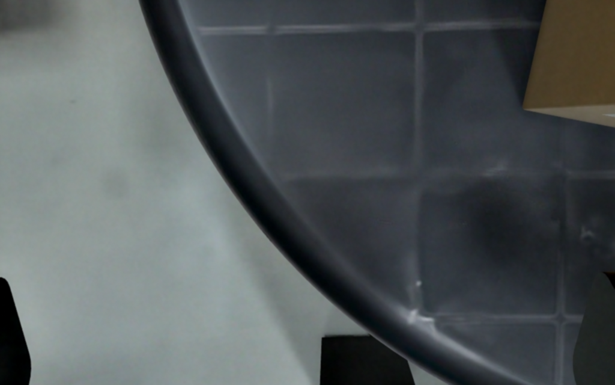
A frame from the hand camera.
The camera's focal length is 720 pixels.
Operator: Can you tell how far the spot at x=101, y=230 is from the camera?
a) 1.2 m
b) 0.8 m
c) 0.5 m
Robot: a)
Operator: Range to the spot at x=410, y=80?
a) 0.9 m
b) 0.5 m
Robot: b)
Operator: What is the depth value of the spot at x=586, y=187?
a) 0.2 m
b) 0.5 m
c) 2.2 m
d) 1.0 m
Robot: b)
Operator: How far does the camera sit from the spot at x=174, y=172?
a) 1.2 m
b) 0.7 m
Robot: a)
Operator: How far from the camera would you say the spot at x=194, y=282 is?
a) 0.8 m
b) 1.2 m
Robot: b)
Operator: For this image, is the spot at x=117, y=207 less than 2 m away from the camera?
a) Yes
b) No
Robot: a)
